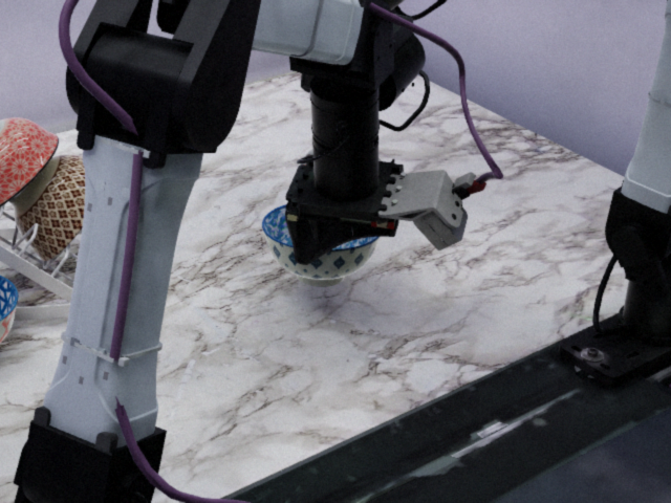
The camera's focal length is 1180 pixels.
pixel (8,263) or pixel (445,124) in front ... pixel (8,263)
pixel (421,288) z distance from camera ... 123 cm
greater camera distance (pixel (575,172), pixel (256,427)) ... pixel (575,172)
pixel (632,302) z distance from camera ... 112 cm
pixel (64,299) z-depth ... 115 cm
